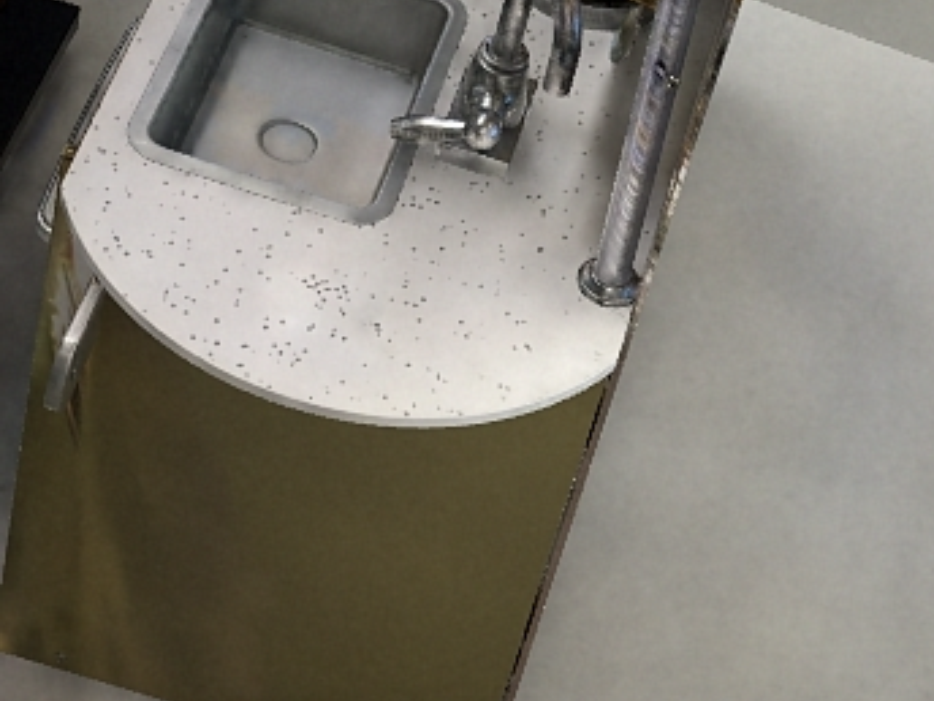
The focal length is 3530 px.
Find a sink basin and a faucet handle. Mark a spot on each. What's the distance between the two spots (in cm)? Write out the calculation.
Sink basin: pixel (362, 44), depth ≈ 257.3 cm
Faucet handle: pixel (414, 126), depth ≈ 240.0 cm
Offset in the image plane ≈ 8.7 cm
Depth offset = 257.3 − 240.0 = 17.3 cm
Distance = √(offset in the image plane² + depth offset²) = √(8.7² + 17.3²) = 19.4 cm
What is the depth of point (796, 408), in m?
3.133
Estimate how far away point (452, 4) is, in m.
2.541
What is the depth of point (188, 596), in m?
2.649
